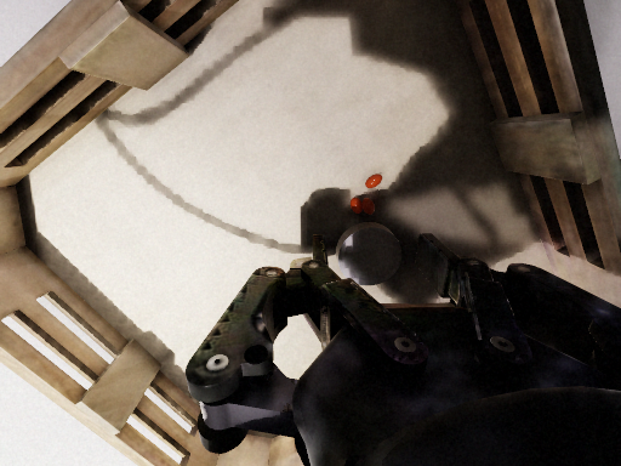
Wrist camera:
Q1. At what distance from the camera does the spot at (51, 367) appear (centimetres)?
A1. Roughly 15.1 cm

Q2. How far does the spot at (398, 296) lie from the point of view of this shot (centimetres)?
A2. Roughly 18.6 cm

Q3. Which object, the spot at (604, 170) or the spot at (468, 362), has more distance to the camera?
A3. The spot at (604, 170)

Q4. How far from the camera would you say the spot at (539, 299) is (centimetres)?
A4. Roughly 10.6 cm

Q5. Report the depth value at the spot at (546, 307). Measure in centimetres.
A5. Roughly 10.3 cm

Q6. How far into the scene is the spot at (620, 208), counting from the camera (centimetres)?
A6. Roughly 11.5 cm

